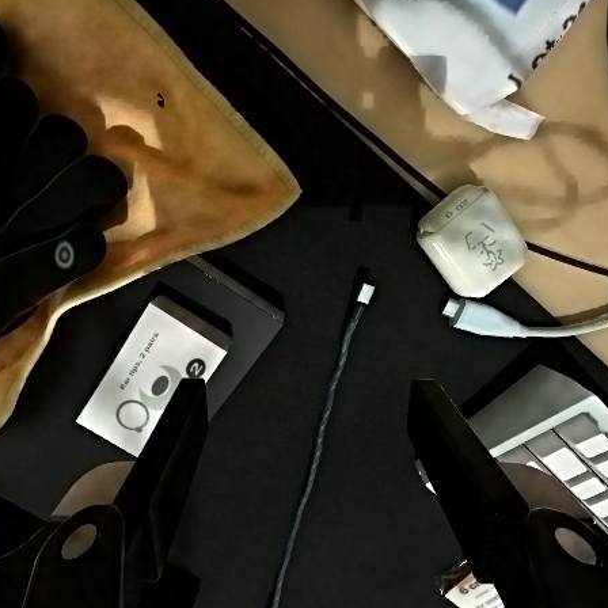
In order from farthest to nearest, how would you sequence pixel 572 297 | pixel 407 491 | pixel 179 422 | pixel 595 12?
pixel 407 491
pixel 572 297
pixel 595 12
pixel 179 422

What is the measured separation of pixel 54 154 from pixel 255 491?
10.11 inches

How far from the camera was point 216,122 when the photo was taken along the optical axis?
0.124 m

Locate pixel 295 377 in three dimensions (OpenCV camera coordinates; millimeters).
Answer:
(-9, 43, 206)

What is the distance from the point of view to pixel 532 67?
0.119 m

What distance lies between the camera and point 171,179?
126mm

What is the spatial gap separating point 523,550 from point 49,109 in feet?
0.802

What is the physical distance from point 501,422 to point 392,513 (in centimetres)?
11.3

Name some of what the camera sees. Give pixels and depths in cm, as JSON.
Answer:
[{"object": "white cable", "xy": [468, 312], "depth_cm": 18.5}, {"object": "blue cable", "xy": [363, 291], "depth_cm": 17.0}, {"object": "white case", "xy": [477, 223], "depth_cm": 14.9}]

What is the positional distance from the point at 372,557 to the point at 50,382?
27.4cm

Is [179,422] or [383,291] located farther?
[383,291]

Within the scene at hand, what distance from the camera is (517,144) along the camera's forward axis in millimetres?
158

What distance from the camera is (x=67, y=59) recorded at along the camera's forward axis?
0.367 feet

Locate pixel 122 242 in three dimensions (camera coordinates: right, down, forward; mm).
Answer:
(-94, -35, 131)

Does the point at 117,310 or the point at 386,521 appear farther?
the point at 386,521

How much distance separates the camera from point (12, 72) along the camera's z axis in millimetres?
114

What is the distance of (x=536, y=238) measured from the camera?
182 millimetres

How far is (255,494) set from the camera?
0.242 meters
